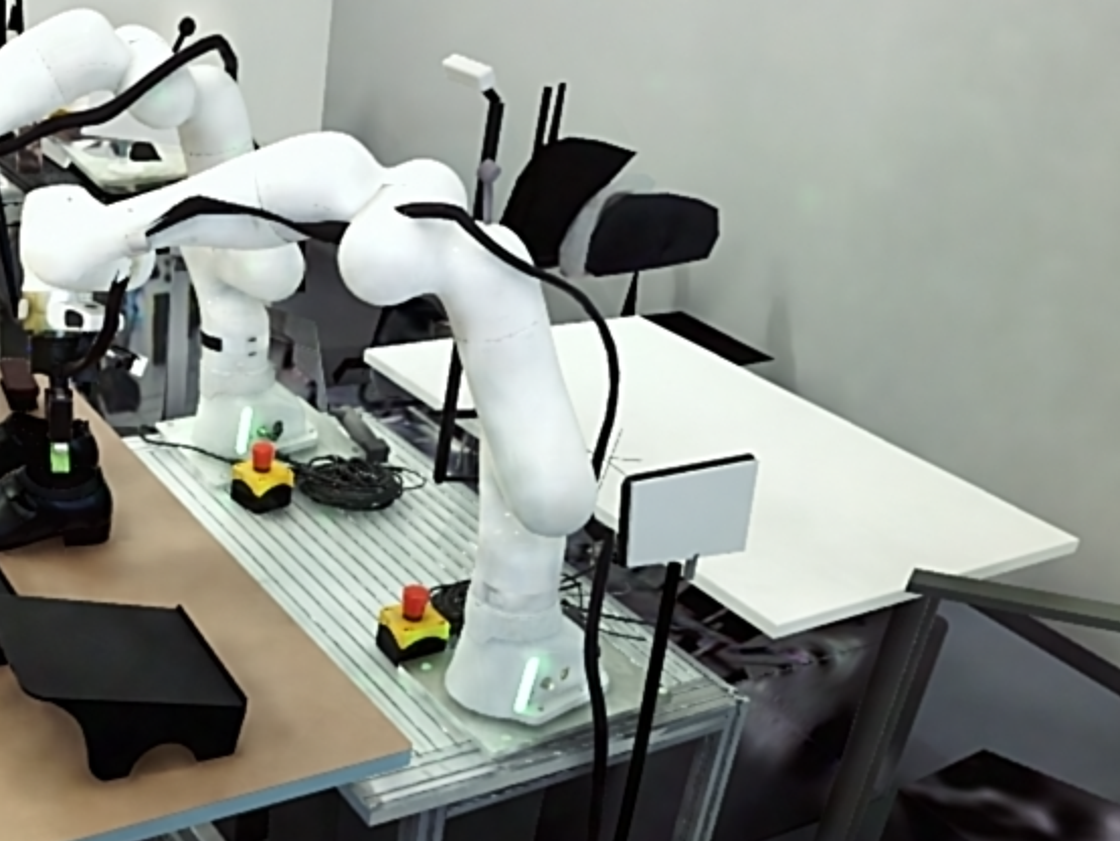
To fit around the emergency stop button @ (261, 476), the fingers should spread 0.3 ft.
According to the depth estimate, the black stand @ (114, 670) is 5.0 ft from the camera.
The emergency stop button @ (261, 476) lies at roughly 7.7 ft from the camera.
